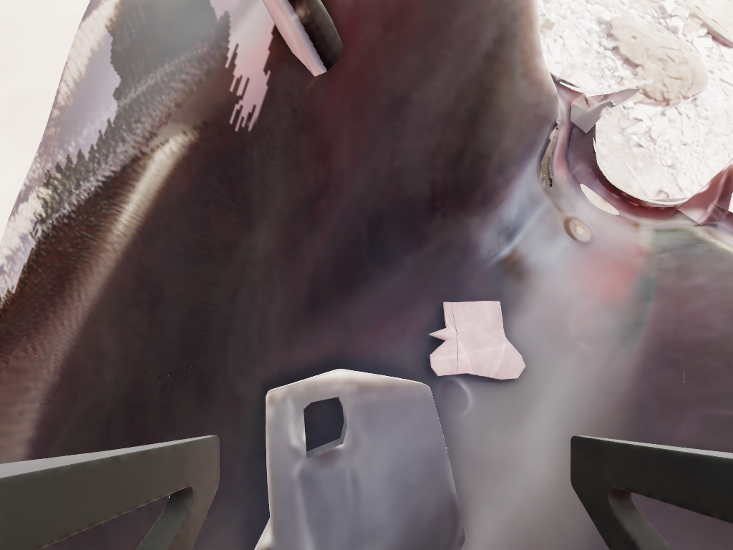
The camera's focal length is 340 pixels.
> If we only count the gripper's forward direction, how far is the panel at (324, 498) from the fingertips in millimeters? Digits only.
77
> Going by the picture from the wrist, should the gripper shift up or shift down to point at the panel at (324, 498)?
down
> Right or left: which way to slide the gripper toward the surface at (248, 1)?
left
> How far is the small boot-shaped scrap at (482, 321) in front of your fingers, counting only the direction they point in millimeters? Digits only.
137
> Along the approach direction, how far is the surface at (24, 195) past the fingertips in millimeters? Digits only.
18
> Give the horizontal offset in the image from the fingertips to the panel at (324, 498). Report lengths in millimeters. Digits only. Positive means right.
-30
> Is the separation between the surface at (129, 271) and the tool tip below 50mm? Return a boolean.
false
